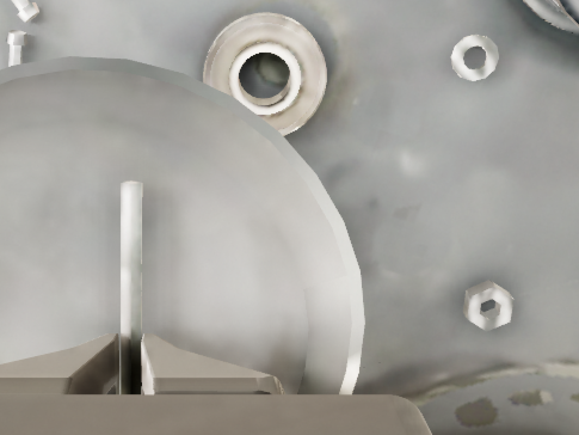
From the camera's viewpoint, the farther of the long silver bolt at (127, 206) and the silver nut at (488, 293) is the silver nut.
Out of the brown bearing at (256, 28) and the surface at (302, 423), the one further from the camera is the brown bearing at (256, 28).
Of the surface at (254, 410) and the surface at (24, 157), the one sitting further away is the surface at (24, 157).
Seen from the camera, the surface at (282, 176) lies at a depth of 8.0 inches.
Along the camera's viewing axis, the surface at (109, 93) is 7.8 inches out.
